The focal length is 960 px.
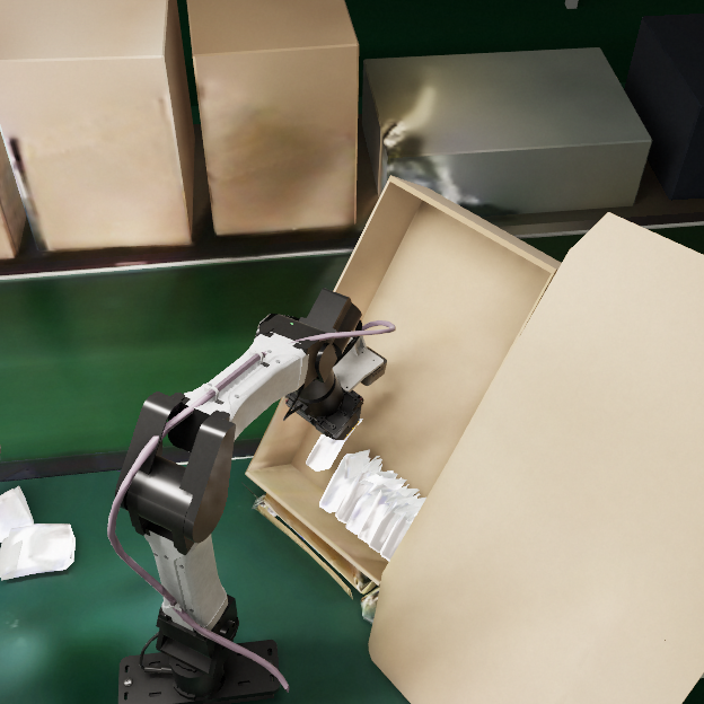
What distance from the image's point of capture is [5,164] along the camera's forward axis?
1.734m

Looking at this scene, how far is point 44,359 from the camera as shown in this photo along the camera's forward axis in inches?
63.44

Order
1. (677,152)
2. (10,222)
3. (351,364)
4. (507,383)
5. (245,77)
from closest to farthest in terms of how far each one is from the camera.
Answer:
1. (507,383)
2. (351,364)
3. (245,77)
4. (10,222)
5. (677,152)

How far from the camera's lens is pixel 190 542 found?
0.952 meters

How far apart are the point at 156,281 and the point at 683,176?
103.5cm

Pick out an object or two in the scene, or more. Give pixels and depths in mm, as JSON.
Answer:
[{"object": "white packet", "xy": [38, 551], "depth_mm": 1341}]

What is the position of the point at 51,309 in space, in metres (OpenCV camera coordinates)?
(-0.523, -0.074, 1.690)

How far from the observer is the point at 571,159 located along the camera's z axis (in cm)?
180.0

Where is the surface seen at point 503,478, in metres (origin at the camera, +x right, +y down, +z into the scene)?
(0.184, 0.154, 1.158)

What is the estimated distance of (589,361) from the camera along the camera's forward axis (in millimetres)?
1100

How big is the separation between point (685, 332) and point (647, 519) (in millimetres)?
209

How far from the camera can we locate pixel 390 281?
137.2 centimetres

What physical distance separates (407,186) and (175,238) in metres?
0.688

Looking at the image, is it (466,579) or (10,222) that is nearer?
(466,579)

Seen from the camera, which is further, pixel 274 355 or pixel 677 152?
pixel 677 152

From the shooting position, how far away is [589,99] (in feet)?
6.163

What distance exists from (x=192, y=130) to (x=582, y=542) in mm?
1265

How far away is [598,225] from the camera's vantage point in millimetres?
1107
